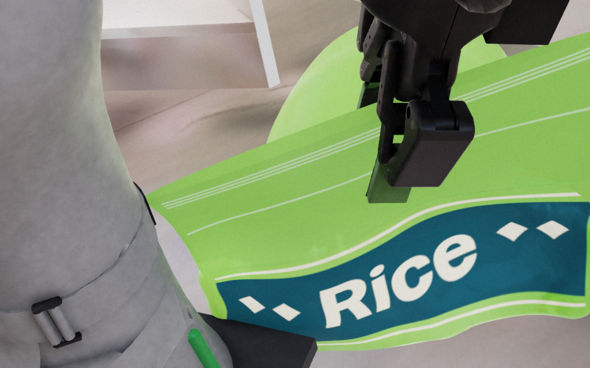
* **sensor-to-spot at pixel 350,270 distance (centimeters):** 51.6
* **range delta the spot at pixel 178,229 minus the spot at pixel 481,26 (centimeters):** 15.3
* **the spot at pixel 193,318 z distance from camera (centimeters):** 45.2
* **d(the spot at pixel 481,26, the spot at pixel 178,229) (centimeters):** 24.2
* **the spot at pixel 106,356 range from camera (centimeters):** 40.8
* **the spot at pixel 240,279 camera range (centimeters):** 52.9
